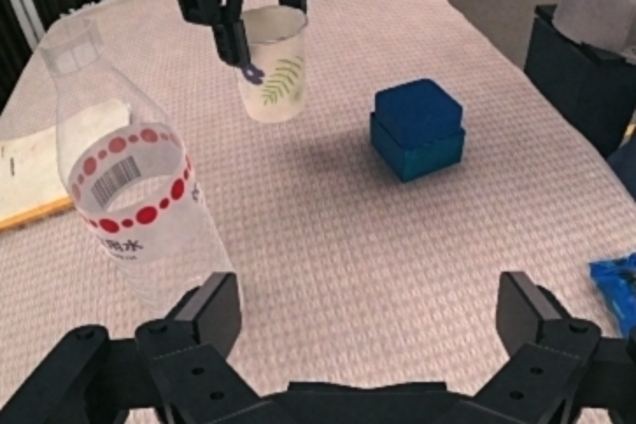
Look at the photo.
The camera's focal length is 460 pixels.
[request] in gripper-cam coordinates, is the clear plastic bottle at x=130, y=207 an up move or a down move? Tell me briefly.
[reply] Nudge it up.
[request] in gripper-cam coordinates, is the white paper cup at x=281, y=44 an up move or a down move? Tell me briefly.
[reply] Nudge it up.
[request] in gripper-cam coordinates, is point x=519, y=156 an up move or a down move? Tell me briefly.
[reply] Nudge it up.
